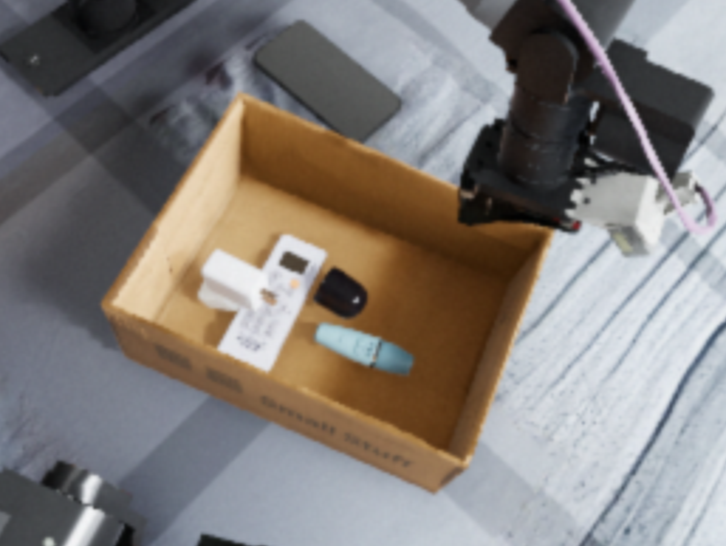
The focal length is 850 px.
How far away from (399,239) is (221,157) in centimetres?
18.5

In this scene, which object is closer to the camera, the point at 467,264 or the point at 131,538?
the point at 131,538

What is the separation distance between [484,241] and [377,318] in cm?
12.0

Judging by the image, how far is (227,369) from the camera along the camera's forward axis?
663 millimetres

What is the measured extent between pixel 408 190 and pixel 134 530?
0.395 metres

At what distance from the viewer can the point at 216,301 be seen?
75.0cm

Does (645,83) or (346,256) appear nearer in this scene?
(645,83)

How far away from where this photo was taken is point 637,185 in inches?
24.60

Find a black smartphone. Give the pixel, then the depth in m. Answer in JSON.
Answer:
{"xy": [289, 52], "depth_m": 0.883}

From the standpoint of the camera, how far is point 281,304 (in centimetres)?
75.9

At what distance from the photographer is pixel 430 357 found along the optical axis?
30.31 inches

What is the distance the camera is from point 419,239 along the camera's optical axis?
800 millimetres

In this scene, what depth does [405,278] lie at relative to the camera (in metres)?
0.798

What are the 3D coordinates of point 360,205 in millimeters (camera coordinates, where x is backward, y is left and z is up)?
(-793, 2, 64)

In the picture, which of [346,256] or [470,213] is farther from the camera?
[346,256]

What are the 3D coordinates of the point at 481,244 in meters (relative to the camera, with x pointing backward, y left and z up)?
(-0.766, -0.108, 0.026)

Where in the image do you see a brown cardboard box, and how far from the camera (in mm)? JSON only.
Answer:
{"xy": [411, 250], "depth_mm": 810}

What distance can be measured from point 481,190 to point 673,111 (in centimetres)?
16.9

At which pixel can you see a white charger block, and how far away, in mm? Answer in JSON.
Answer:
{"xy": [221, 278], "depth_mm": 707}

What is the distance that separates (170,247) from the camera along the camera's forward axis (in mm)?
738
